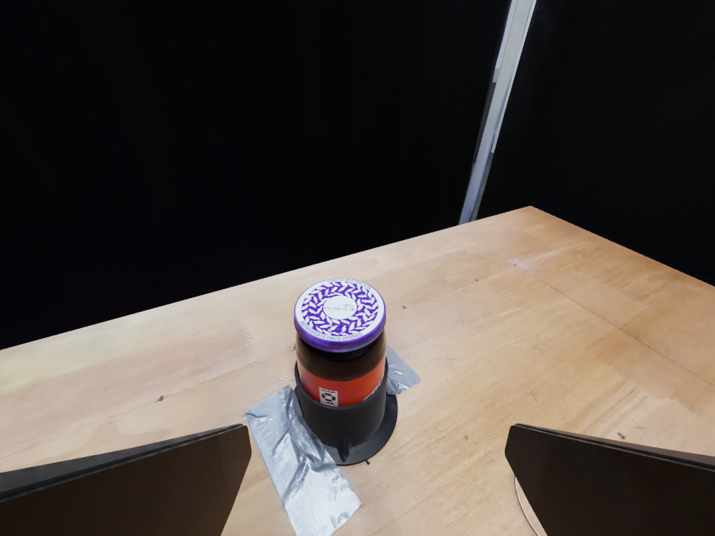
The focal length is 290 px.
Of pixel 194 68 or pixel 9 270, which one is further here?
pixel 9 270

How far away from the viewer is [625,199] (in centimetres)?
51.7

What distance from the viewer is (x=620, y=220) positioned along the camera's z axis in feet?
1.746

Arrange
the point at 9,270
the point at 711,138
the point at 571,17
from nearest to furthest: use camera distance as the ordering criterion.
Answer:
the point at 711,138, the point at 9,270, the point at 571,17

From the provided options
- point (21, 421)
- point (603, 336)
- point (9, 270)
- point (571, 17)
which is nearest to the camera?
point (21, 421)

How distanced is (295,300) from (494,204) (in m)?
0.661

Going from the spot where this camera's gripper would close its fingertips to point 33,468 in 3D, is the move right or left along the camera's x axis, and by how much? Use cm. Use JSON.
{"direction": "left", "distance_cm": 4.6}

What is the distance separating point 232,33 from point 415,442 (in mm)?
685

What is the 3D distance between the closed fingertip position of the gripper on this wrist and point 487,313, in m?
0.347

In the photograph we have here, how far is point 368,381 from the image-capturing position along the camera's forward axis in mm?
207

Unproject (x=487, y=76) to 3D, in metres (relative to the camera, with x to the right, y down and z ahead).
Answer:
(0.314, -0.464, 0.691)

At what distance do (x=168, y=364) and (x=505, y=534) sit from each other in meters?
0.347

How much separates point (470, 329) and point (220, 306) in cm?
33.2

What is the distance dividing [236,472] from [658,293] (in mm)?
590

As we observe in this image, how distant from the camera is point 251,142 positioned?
0.525 metres

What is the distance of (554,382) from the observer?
0.305 metres

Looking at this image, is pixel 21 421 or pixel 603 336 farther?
pixel 603 336

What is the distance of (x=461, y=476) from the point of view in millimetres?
236

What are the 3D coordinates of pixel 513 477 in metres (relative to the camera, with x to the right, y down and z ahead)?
(0.129, 0.173, 0.236)

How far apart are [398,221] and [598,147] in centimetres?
46.2

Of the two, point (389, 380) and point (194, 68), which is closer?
point (389, 380)

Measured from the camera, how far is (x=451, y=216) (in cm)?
90.5

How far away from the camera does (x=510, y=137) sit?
724 mm

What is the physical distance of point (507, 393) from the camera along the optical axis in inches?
11.58

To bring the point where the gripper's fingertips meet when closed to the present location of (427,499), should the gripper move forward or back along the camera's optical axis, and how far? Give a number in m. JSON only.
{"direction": "forward", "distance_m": 0.141}

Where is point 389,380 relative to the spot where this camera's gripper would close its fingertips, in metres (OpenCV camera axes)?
(0.027, 0.068, 0.217)

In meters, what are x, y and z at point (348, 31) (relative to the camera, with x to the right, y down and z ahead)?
(-0.016, -0.446, 0.539)
